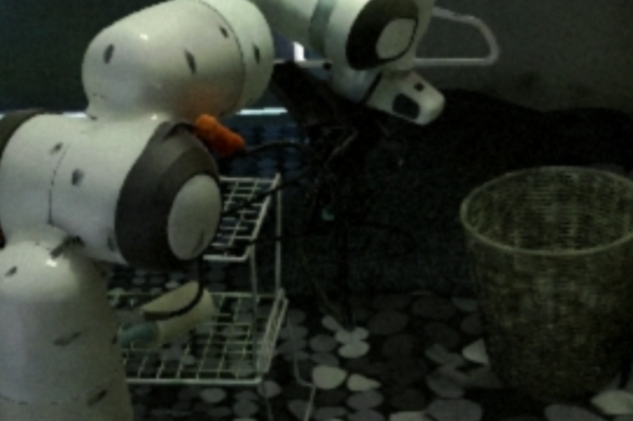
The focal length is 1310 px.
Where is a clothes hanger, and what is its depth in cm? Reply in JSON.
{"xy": [482, 26], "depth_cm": 179.0}
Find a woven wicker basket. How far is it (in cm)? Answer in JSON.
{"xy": [522, 352], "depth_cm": 193.3}
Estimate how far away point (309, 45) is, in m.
1.346
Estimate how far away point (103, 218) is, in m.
1.011
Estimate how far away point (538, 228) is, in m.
2.082
